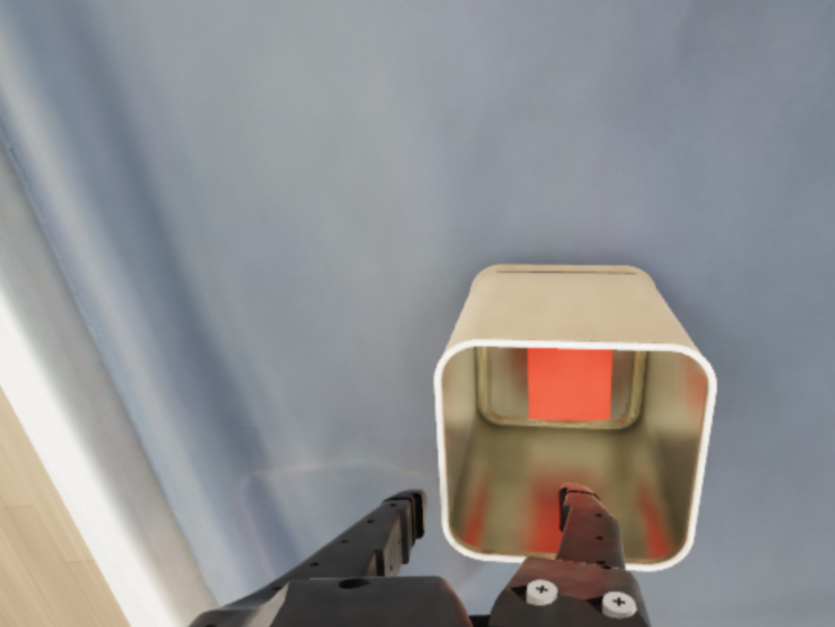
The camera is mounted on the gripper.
lateral and vertical gripper move to the spot at (161, 331):
Left 5.6 in, then up 1.3 in.
wrist-cam TCP alignment to the spot at (621, 302):
Right 1.8 in, then up 2.1 in.
